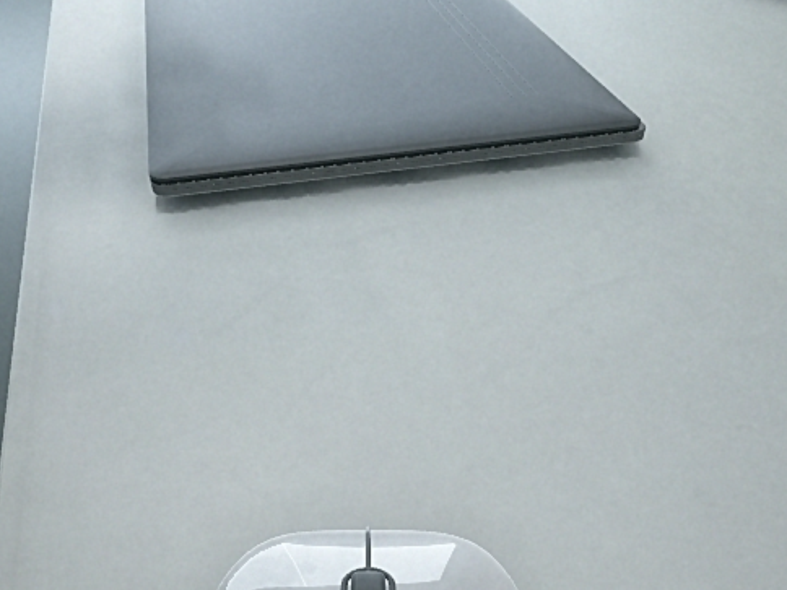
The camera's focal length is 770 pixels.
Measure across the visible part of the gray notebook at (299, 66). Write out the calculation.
Actual size: about 20.7 cm
Edges: (146, 81), (557, 43)
Size in the image = sqrt((557 - 146)^2 + (81 - 43)^2) = 413 px
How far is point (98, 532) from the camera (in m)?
0.19
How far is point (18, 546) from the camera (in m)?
0.19
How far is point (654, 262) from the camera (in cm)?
28.1
